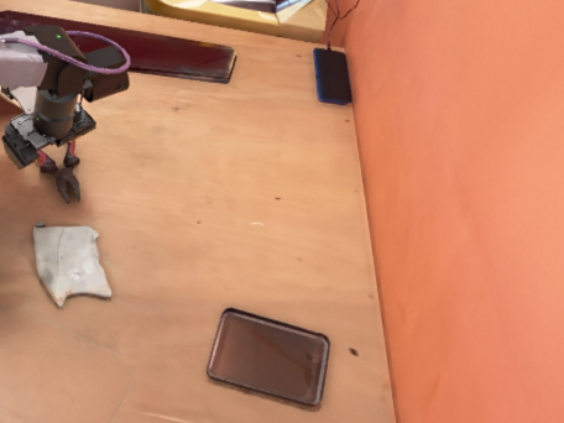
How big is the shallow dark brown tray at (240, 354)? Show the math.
True size ≈ 17.8 cm
Edge pixels: (214, 341), (326, 372)
Size in the image = √((326 - 214)² + (372 - 341)²) = 116 px
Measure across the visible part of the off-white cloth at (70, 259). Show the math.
True size ≈ 9.2 cm
Edge pixels: (35, 266), (98, 255)
Size in the image = √((98 - 35)² + (266 - 255)²) = 64 px
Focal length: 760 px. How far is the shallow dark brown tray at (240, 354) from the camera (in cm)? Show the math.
Depth = focal length × true size / size in the image = 760 × 17.8 / 116 = 116.6 cm
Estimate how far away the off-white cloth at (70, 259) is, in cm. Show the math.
Depth = focal length × true size / size in the image = 760 × 9.2 / 64 = 109.2 cm
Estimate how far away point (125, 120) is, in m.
1.40
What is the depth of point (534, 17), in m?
0.94
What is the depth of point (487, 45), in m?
1.05
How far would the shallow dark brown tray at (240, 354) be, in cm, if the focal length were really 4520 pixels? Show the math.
Depth = focal length × true size / size in the image = 4520 × 17.8 / 116 = 693.6 cm
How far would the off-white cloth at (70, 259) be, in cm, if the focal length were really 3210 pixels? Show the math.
Depth = focal length × true size / size in the image = 3210 × 9.2 / 64 = 461.4 cm
